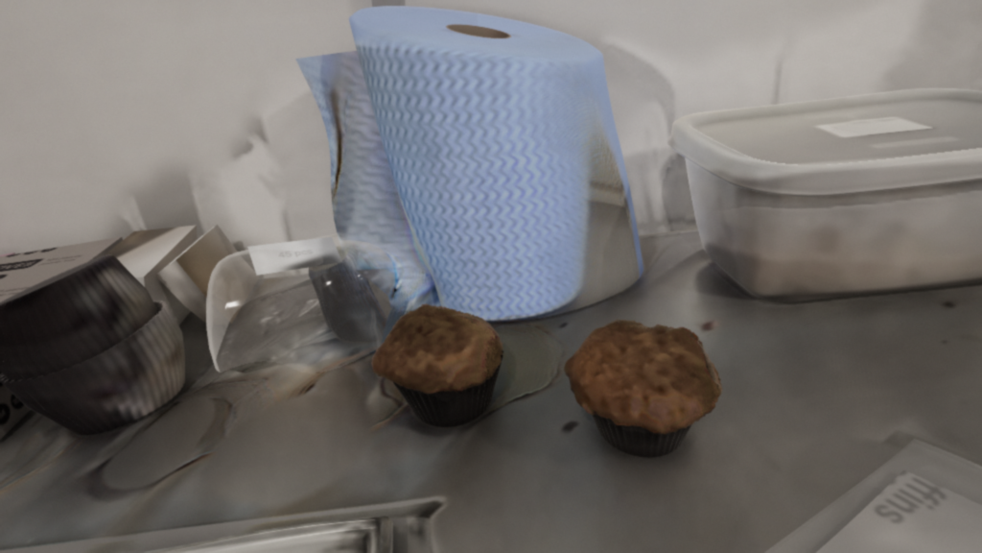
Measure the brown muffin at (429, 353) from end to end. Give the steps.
True size ≈ 7.2 cm
Opposite edges: (393, 327), (491, 398)
Size in the image = √((491 - 393)² + (398 - 327)²) = 121 px
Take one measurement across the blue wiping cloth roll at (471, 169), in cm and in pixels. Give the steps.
True size ≈ 25.0 cm
Opposite edges: (439, 8), (503, 323)
Size in the image = √((503 - 439)² + (323 - 8)²) = 321 px
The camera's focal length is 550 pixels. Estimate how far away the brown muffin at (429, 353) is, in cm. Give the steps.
Distance from the camera = focal length · true size / size in the image = 550 · 7.2 / 121 = 32.7 cm
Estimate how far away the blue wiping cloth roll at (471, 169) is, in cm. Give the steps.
Distance from the camera = focal length · true size / size in the image = 550 · 25.0 / 321 = 42.8 cm
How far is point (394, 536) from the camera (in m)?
0.261
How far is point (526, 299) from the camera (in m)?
0.425
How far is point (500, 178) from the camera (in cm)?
38.7
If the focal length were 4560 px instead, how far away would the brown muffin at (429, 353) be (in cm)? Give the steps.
Distance from the camera = focal length · true size / size in the image = 4560 · 7.2 / 121 = 271.3 cm
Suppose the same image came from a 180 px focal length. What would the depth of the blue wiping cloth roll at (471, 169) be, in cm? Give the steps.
Distance from the camera = focal length · true size / size in the image = 180 · 25.0 / 321 = 14.0 cm
